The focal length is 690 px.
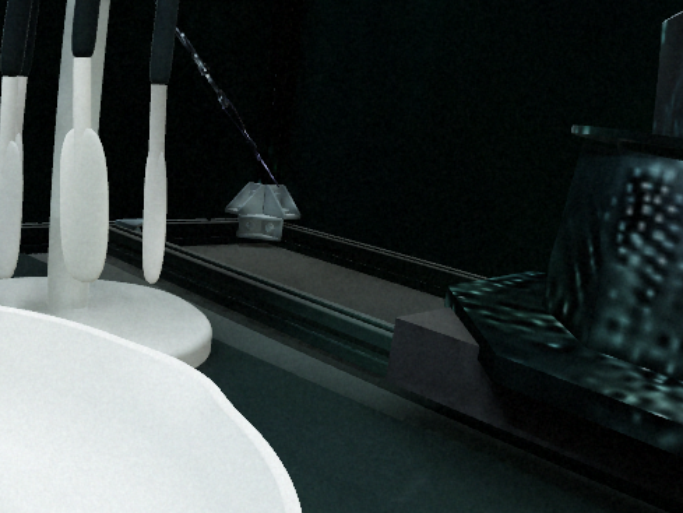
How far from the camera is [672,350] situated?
0.21m

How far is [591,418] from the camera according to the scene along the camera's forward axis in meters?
0.19

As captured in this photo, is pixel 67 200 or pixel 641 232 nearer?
pixel 641 232

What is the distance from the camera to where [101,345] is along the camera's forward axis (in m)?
0.11

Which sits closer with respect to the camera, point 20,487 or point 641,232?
point 20,487

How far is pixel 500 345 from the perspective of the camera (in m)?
0.23

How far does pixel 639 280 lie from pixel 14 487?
0.20 metres

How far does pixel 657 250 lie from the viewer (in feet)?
0.70

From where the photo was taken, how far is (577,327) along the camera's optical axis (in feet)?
0.80

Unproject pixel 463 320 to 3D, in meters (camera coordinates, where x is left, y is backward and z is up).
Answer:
(-0.047, -0.264, -0.025)

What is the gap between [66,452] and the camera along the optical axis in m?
0.11

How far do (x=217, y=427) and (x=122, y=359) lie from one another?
0.03 m

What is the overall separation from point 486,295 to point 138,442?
20.9cm

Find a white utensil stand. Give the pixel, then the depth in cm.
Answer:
(80, 95), 24.7 cm

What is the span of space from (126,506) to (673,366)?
18.4 centimetres

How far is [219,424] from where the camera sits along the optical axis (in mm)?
92

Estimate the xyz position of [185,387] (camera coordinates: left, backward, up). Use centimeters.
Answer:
(2.3, -10.1, -2.0)
